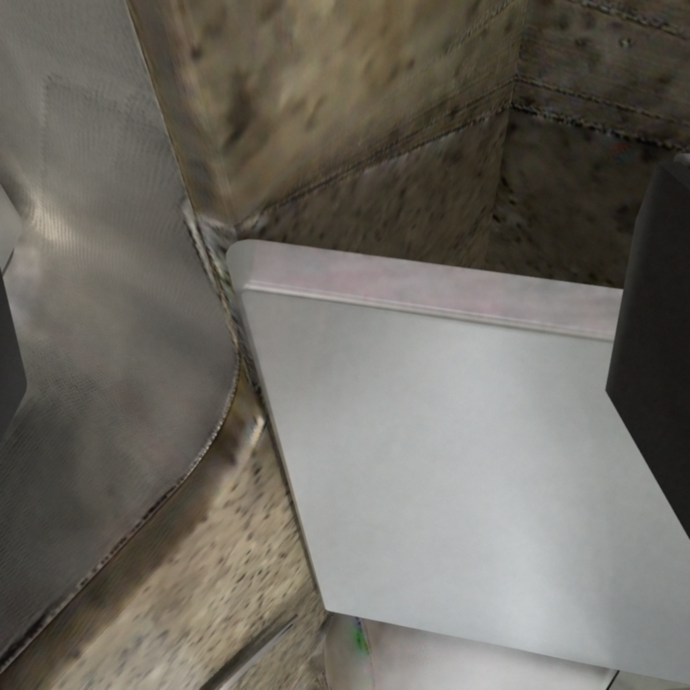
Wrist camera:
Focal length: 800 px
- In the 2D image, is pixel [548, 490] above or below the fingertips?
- below
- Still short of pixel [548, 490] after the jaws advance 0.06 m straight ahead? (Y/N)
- Y
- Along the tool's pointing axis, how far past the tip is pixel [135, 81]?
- approximately 0.139 m
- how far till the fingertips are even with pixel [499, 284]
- approximately 0.112 m
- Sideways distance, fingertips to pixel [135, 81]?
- left 0.042 m
